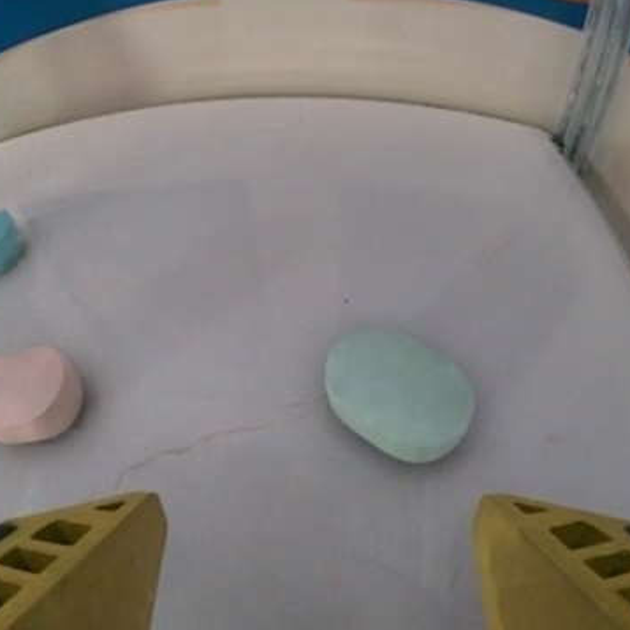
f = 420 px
(1) Depth estimate for the pink charging case at (29, 384), please. Measure in cm.
Solution: ~14.9 cm
(2) Give me the depth of the mint charging case at (366, 380). Measure in cm.
Solution: ~14.8 cm
(3) Give me the depth of the spot at pixel (249, 9). Measure in cm.
Solution: ~37.1 cm
(4) Please compute the straight-line distance between the pink charging case at (29, 384) and the mint charging case at (366, 380). Measure in cm.
Solution: ~14.1 cm
(5) Please determine whether the spot at pixel (182, 291) is closer to the camera than the spot at pixel (372, 560).
Solution: no
